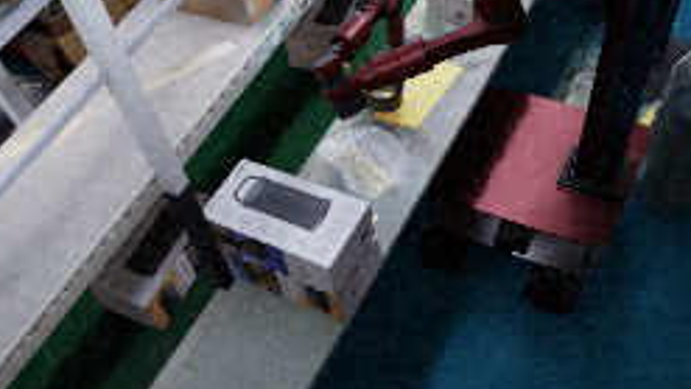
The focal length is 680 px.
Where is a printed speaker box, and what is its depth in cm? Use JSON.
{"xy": [253, 228], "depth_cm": 154.5}
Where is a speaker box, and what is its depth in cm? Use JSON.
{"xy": [250, 272], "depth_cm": 170.1}
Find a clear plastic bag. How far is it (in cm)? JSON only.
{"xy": [373, 152], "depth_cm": 190.7}
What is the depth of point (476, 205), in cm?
219.4
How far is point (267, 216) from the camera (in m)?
1.555
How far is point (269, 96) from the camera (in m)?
2.155
